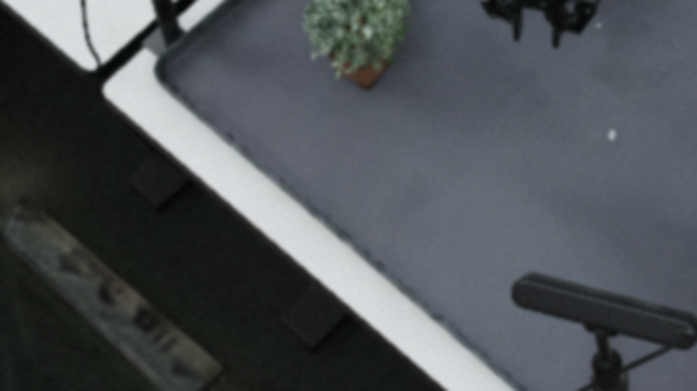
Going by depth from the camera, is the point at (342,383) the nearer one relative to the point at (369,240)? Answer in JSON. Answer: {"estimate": false}
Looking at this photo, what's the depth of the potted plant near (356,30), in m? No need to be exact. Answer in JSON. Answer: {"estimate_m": 2.3}
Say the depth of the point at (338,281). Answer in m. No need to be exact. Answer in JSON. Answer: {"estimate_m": 2.3}
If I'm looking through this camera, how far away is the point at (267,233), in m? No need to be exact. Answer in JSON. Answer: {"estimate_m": 2.3}
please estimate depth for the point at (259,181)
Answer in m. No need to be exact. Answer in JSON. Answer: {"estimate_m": 2.4}
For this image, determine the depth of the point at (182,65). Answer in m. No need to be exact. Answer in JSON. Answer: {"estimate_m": 2.5}
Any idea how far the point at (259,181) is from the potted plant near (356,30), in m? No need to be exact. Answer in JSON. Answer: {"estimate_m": 0.2}
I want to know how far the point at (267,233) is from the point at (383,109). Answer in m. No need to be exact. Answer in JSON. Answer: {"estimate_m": 0.2}
